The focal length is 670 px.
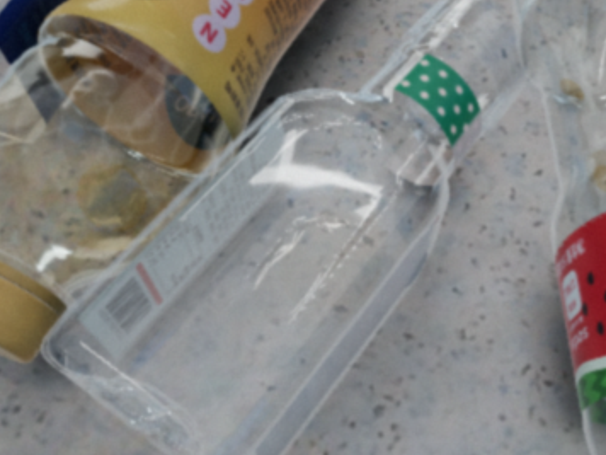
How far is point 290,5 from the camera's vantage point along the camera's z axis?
22.3 cm

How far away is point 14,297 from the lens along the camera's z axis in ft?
0.567

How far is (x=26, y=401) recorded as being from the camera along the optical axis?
0.204 metres

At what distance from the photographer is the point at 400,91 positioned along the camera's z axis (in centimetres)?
19.5

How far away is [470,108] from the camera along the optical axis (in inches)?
7.88

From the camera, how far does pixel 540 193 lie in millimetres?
231

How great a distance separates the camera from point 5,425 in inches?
7.89
